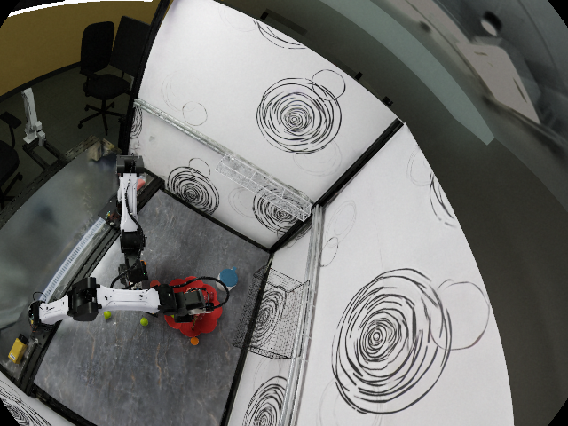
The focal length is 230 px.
Prompt: Please tell me whether the surface at (297, 161) or the surface at (142, 237) is farther from the camera.
Response: the surface at (297, 161)

Prompt: What's the depth to the surface at (35, 298)? I need it in millimeters.
Response: roughly 474 mm

Prompt: Now determine: the surface at (264, 163) or the surface at (202, 380), which is farther from the camera?
Response: the surface at (264, 163)

Prompt: What's the camera's distance to the surface at (307, 201)? I need it in millimeters.
Response: roughly 1046 mm

Prompt: What's the distance from my viewpoint to the surface at (172, 43)? I need it in millimeters.
Response: roughly 683 mm

